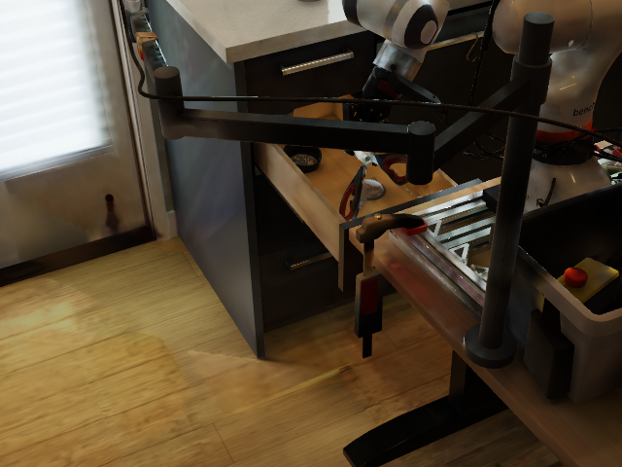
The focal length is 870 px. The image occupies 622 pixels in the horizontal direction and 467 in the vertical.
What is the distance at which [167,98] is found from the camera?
0.907 meters

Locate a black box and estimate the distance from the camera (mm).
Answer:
[551,371], 1154 mm

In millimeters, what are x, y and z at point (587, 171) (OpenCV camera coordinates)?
(442, -99, 1394)

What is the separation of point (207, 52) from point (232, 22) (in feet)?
0.385

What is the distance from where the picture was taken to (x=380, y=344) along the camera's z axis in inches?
92.60

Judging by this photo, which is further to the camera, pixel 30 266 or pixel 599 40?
pixel 30 266

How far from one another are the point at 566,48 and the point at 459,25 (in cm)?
67.7

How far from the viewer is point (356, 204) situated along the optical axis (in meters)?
1.704

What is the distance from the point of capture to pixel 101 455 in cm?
207.2

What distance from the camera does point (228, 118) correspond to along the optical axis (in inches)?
35.96

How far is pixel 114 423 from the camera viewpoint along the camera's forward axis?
2.149 metres

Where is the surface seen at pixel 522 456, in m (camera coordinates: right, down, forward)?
(0.498, 0.526, 2.052)

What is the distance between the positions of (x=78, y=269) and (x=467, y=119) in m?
1.924

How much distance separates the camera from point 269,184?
2.010m

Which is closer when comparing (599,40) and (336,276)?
(599,40)

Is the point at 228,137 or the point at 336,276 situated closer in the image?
the point at 228,137

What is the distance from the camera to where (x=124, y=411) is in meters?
2.181

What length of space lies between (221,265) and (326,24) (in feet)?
2.668
